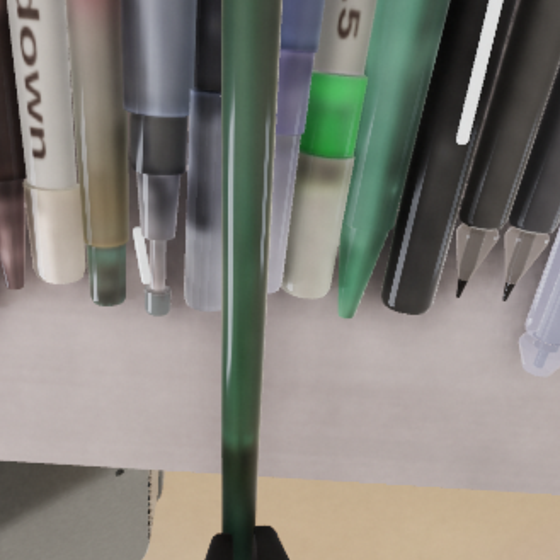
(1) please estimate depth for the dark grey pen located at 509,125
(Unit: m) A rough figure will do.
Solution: 0.09m.
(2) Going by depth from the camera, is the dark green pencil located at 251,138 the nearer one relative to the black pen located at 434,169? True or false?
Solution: True.
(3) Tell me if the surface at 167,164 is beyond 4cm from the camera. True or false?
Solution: True.
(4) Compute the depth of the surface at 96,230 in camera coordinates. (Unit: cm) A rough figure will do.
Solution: 10cm.
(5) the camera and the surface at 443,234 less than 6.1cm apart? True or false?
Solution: False.
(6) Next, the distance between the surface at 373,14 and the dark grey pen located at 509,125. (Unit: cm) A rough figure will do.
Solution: 3cm.
